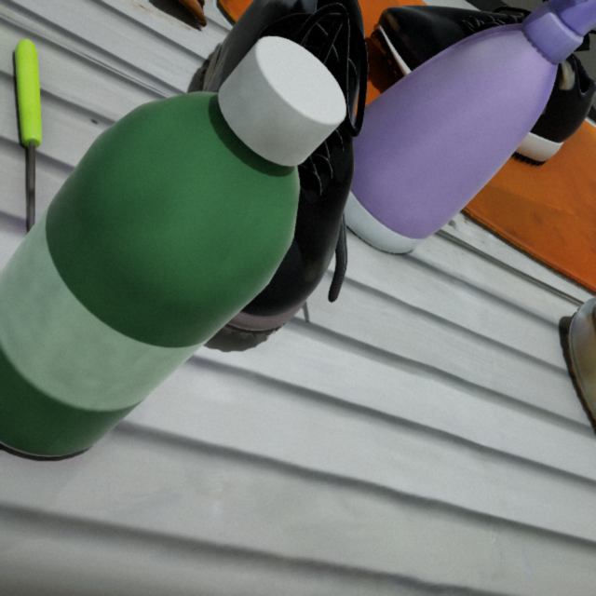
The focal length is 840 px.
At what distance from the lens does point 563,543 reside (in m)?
0.458

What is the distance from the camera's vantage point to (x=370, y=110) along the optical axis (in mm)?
483

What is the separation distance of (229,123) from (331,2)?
21.8cm

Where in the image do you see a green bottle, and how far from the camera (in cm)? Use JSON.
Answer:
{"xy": [185, 249], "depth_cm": 21.6}

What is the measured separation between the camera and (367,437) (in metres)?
0.404

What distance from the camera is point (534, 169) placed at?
2.401 ft

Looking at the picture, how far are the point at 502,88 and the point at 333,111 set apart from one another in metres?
0.251

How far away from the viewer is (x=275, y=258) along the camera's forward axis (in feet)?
0.764

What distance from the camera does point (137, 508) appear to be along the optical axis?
0.997 ft

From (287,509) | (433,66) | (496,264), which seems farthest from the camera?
(496,264)

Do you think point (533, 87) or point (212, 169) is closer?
point (212, 169)

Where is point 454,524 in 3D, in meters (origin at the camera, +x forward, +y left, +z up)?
(0.409, -0.076, -0.110)

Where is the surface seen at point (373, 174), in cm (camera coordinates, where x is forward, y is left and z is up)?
(47.2, -4.2, 6.9)

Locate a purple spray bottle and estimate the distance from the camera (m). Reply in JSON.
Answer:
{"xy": [442, 155], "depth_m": 0.454}

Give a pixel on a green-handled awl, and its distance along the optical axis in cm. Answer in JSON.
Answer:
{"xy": [31, 74], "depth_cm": 38.1}

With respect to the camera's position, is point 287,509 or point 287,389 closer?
point 287,509

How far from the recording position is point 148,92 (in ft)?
1.463

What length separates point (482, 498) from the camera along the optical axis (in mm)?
434

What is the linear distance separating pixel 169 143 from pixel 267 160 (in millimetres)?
25

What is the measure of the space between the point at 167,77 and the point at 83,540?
10.73 inches
